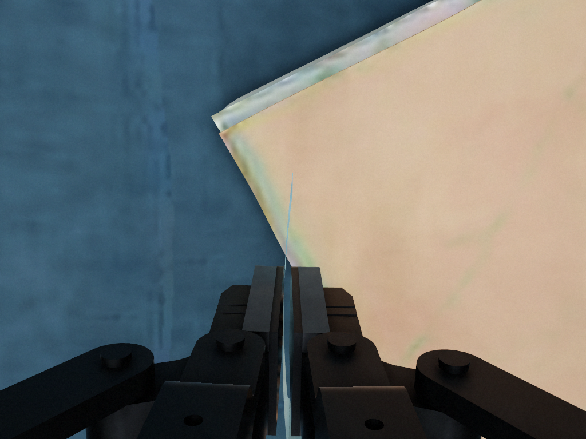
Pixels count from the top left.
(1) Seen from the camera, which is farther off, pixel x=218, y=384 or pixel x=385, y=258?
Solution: Pixel x=385, y=258
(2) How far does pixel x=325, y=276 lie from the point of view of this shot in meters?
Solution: 0.21 m
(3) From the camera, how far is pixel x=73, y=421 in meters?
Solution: 0.10 m
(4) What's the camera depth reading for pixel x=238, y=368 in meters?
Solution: 0.11 m
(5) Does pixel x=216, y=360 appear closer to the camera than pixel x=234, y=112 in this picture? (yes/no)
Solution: Yes
